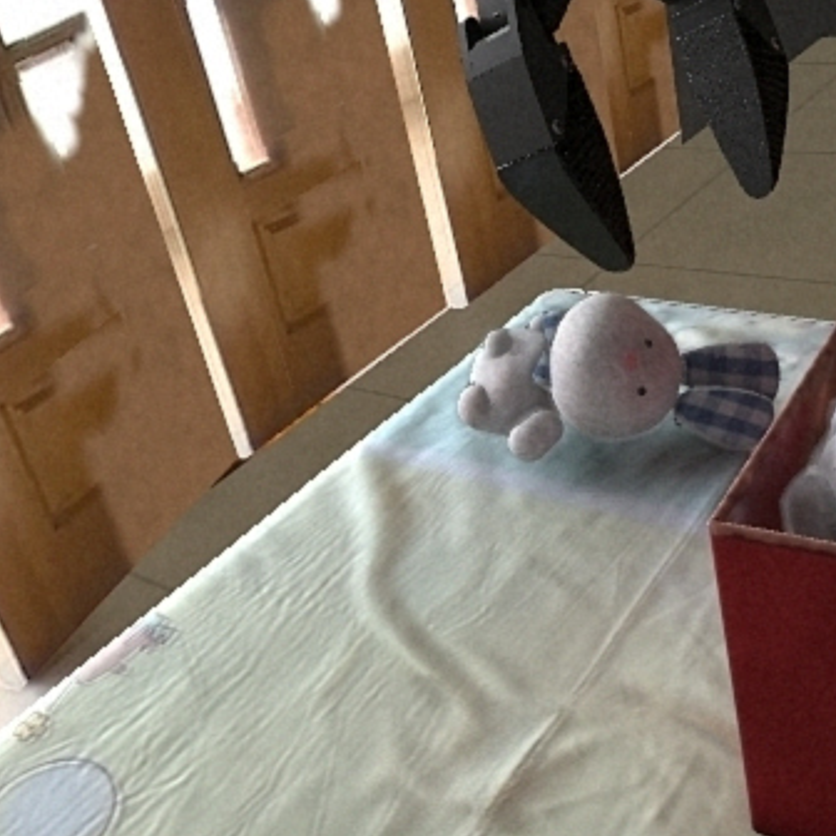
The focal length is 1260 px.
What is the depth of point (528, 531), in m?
0.601
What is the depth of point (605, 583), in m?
0.554
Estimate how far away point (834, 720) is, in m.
0.375
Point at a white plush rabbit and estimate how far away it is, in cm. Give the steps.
Location: (727, 394)
Opposite edges: (465, 384), (780, 362)
Apparent size = √((780 - 465)² + (384 - 362)²) = 316 px
True size ≈ 15.6 cm
Depth = focal length · true size / apparent size = 1260 · 15.6 / 316 = 62.2 cm
